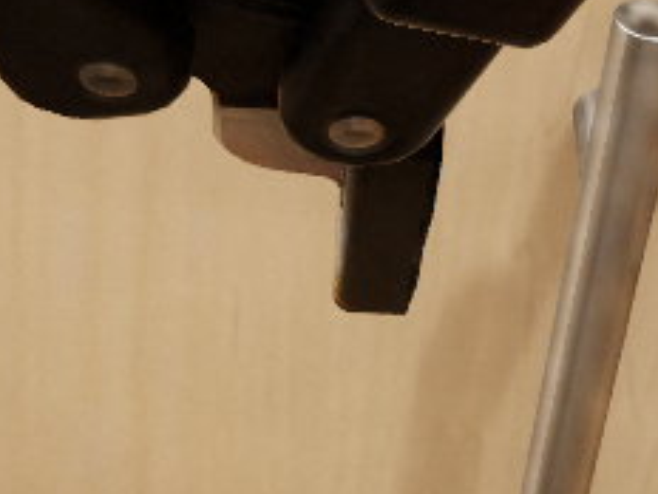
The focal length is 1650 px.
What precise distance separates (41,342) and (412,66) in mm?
208

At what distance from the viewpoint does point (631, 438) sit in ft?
1.038

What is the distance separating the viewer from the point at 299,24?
0.120m

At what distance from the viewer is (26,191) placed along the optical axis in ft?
0.952

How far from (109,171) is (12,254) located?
1.06 inches

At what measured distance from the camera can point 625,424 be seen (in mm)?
314

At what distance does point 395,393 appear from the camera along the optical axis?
12.33 inches

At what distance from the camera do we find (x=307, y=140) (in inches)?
4.92

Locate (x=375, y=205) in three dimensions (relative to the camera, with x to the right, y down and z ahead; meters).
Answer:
(0.004, -0.004, 0.141)

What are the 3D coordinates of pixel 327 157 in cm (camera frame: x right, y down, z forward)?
(0.0, -0.7, 12.7)

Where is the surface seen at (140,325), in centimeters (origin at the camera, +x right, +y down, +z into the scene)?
(-3.5, 1.5, 30.7)

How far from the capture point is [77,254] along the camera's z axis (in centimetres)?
29.8

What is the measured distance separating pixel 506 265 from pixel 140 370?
0.073 m

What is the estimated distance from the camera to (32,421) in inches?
12.76

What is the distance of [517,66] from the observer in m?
0.268
